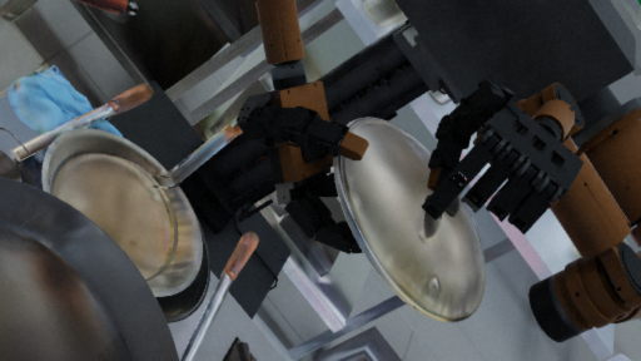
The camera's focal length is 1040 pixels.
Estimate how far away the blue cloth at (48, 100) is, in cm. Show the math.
True size ≈ 8.8 cm
Endpoints: (34, 71), (60, 125)
Apparent size = √((60 - 34)² + (125 - 71)²) = 60 px
Depth = focal length × true size / apparent size = 1040 × 8.8 / 60 = 152.5 cm
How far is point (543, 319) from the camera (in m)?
1.557
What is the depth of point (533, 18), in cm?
170.8
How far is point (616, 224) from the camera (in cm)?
149.2
